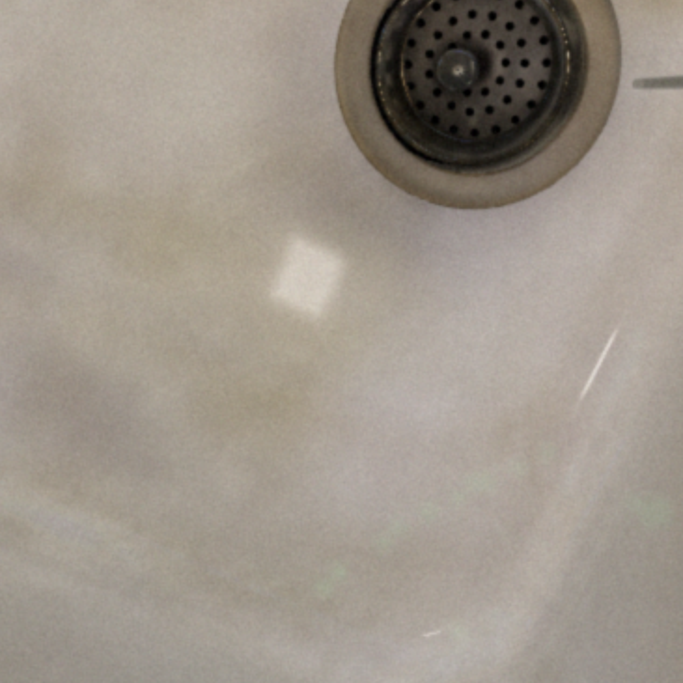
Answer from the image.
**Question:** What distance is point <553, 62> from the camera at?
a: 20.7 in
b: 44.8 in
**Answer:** a

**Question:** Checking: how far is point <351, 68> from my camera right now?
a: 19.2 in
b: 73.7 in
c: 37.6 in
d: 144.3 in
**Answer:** a

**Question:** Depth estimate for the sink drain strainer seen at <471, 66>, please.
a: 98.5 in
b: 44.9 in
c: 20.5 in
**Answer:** c

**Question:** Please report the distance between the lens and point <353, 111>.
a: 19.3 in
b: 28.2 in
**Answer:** a

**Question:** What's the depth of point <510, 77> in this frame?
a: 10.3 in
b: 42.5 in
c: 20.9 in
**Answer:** c

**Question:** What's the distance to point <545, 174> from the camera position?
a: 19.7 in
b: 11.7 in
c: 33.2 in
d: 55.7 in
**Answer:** a

